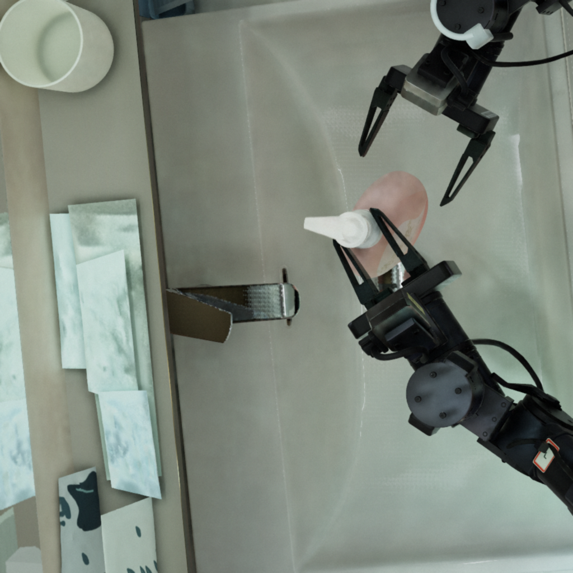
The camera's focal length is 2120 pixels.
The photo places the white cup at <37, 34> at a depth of 193 centimeters.
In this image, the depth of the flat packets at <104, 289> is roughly 191 centimeters.
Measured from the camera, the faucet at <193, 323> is 202 centimeters away.
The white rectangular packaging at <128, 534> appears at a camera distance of 188 centimeters.
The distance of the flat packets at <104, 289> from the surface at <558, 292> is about 49 centimeters.
